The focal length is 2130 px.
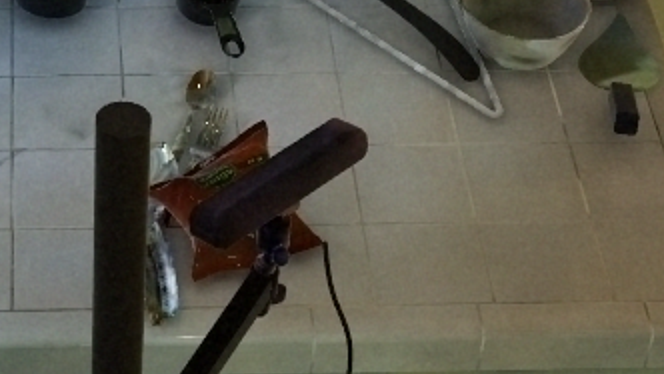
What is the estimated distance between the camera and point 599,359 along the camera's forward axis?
198.9 cm

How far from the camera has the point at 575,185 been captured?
2.112 m

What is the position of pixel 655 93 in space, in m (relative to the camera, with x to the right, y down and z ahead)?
(0.335, -0.098, 2.227)

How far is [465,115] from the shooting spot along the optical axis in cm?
217.5

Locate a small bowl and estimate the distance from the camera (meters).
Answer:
(537, 23), 2.290 meters

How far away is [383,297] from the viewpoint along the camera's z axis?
1977mm

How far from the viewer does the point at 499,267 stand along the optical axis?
2019 mm

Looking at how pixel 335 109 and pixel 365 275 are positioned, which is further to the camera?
pixel 335 109

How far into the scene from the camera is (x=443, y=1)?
7.581ft

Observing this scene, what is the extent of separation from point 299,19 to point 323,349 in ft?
1.518

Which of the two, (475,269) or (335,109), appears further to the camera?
(335,109)

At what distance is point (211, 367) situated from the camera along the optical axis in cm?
165.2

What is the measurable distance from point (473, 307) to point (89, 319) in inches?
13.94

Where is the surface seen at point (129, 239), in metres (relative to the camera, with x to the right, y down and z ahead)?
(-0.106, 0.027, 1.111)

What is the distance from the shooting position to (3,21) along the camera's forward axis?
2.223 metres

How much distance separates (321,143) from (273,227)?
77 millimetres

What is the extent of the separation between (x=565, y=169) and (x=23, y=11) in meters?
0.593
